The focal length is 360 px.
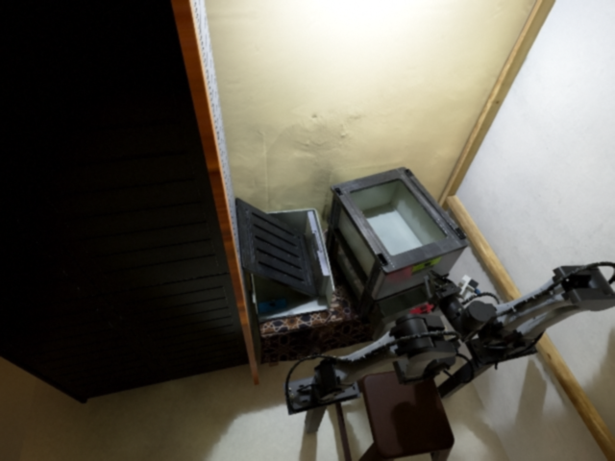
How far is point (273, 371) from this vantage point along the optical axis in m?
1.615

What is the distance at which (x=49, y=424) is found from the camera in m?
1.447

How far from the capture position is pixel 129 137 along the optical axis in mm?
617

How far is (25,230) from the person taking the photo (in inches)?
28.42

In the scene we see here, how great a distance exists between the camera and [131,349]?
1222mm

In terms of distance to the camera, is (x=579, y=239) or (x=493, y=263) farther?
(x=493, y=263)

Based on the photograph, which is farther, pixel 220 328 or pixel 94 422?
pixel 94 422

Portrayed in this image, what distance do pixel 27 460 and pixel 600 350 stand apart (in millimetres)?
1967

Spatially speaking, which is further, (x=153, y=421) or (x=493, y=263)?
(x=153, y=421)

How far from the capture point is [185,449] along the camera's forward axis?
1416 mm

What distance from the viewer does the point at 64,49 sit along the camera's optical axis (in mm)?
493

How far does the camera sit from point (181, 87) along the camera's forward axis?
57.5cm

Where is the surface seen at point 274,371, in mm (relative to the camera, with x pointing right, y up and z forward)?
(-147, -624, 1615)

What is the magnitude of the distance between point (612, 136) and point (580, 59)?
223 mm

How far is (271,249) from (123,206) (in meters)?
0.617

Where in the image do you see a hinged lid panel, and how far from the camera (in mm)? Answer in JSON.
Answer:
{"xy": [287, 261], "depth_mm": 1327}

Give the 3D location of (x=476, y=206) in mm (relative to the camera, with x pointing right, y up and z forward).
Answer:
(664, 93, 1433)

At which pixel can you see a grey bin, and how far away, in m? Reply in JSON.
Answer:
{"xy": [299, 305], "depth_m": 1.354}

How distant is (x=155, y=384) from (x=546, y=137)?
5.622 feet
